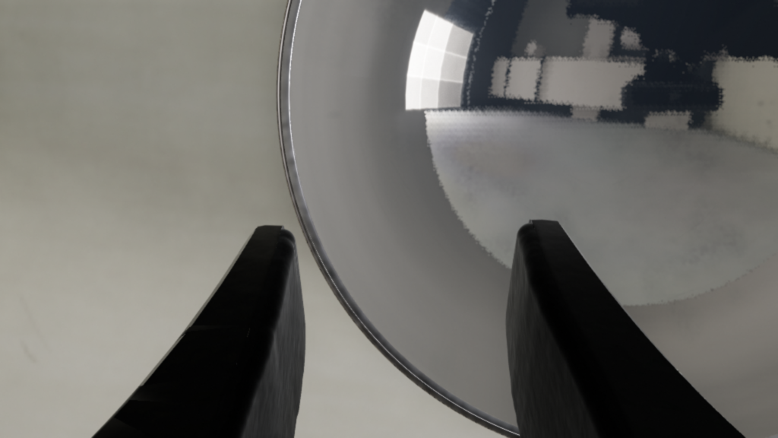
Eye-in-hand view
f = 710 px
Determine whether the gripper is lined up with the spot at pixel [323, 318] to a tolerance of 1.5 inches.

no

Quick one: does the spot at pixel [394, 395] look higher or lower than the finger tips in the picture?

lower

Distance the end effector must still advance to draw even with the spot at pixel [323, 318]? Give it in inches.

3.1 inches

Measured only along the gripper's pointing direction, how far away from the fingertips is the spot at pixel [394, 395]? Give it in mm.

64 millimetres

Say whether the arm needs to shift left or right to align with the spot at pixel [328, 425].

left

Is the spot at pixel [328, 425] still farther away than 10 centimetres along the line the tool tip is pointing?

no

